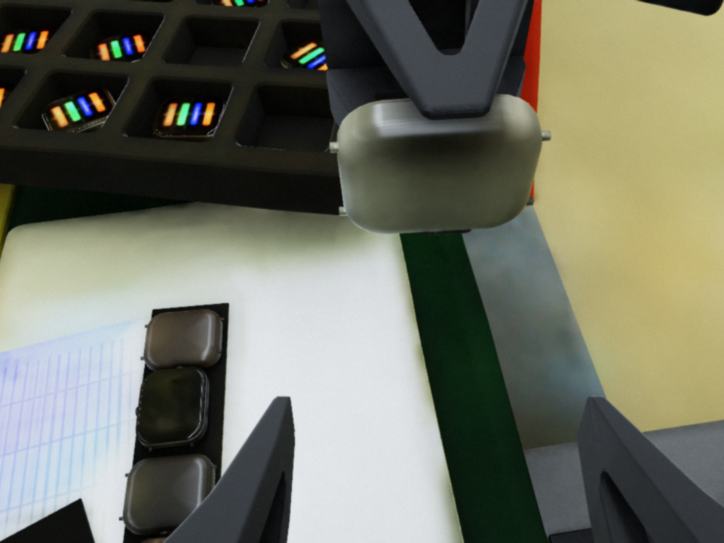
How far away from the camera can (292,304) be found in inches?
17.29

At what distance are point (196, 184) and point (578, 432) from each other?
1.082 feet

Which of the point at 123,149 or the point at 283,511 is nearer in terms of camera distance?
the point at 283,511

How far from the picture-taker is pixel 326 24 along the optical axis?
0.20 m

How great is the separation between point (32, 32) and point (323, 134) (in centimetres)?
26.2

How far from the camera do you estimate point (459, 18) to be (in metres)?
0.23

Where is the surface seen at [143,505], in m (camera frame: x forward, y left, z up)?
(0.348, 0.119, -0.128)

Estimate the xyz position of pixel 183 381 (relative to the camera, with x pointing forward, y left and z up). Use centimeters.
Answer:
(39.1, 11.0, -6.8)

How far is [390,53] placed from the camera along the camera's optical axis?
0.475ft

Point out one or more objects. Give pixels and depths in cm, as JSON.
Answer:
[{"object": "dark watch", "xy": [174, 390], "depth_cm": 38.8}]

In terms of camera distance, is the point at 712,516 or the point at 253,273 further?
the point at 253,273

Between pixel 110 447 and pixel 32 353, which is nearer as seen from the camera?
pixel 110 447

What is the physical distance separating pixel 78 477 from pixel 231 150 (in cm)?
21.7

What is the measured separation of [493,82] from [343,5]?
80 millimetres

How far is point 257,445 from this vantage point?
0.372 ft

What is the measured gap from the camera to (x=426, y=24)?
0.752 ft

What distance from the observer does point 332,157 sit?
39.3 cm

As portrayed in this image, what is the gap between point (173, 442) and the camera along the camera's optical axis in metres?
0.37
